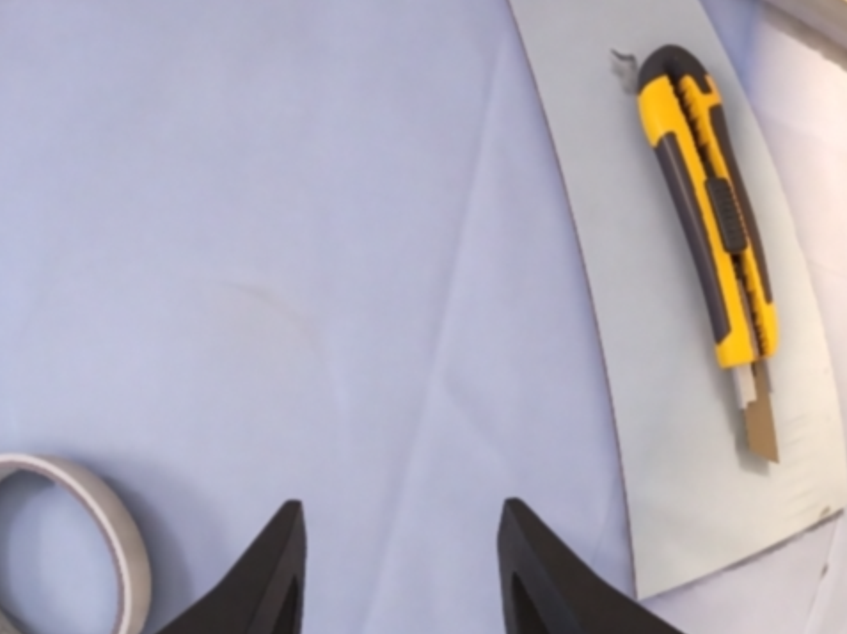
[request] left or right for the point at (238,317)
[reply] Left.
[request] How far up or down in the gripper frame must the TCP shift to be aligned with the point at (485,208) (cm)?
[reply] Up by 3.1 cm.
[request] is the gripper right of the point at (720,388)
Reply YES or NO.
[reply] NO.
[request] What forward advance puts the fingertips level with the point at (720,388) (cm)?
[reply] Roughly 6.7 cm.
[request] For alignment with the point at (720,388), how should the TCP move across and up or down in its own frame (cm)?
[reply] Right by 11.8 cm, down by 2.1 cm.
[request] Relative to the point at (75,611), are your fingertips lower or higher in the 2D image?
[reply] Higher.
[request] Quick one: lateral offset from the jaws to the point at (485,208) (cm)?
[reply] Right by 3.3 cm.
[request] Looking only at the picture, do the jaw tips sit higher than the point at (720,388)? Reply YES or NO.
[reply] NO.
